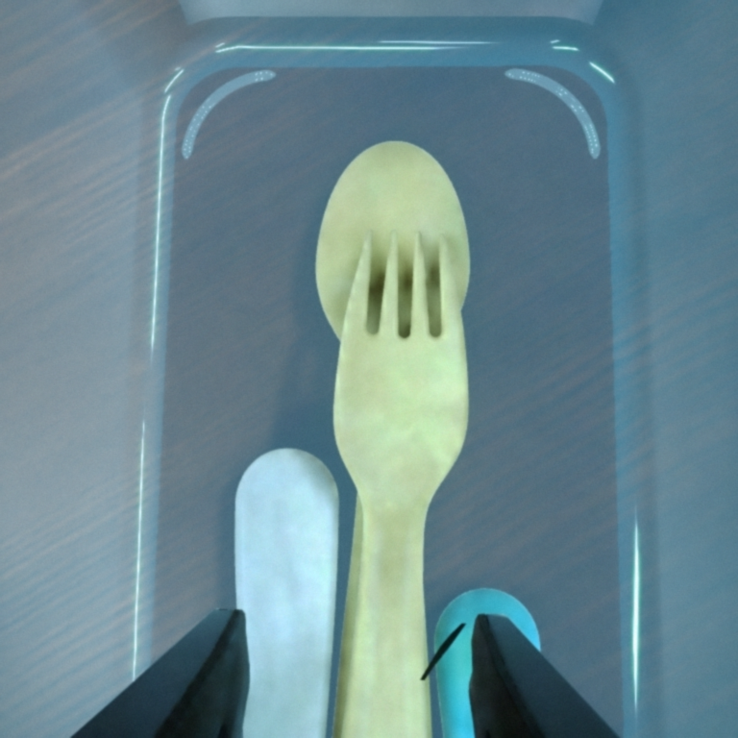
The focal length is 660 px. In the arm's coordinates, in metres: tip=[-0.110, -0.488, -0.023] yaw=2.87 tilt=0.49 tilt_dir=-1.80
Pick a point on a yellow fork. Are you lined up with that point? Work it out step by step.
Yellow fork: pixel (422, 402)
Going straight down, the gripper lands at: (367, 593)
Gap right in the picture: about 0.010 m
Gap up in the picture: about 0.037 m
Picture right, in the arm's axes = (cos(yaw), sin(yaw)) = (cos(2.87), sin(2.87)) = (-0.963, 0.268)
Picture up, in the arm's axes = (-sin(yaw), cos(yaw)) = (-0.268, -0.963)
Move = gap right * picture right + gap up * picture up = 0.010 * (-0.963, 0.268) + 0.037 * (-0.268, -0.963) = (-0.020, -0.033) m
Target = tip + move = (-0.110, -0.488) + (-0.020, -0.033) = (-0.130, -0.521) m
Distance to move = sqrt((-0.020)^2 + (-0.033)^2) = 0.039 m
Lined up (within 0.02 m)? 0.039 >= 0.02, so no
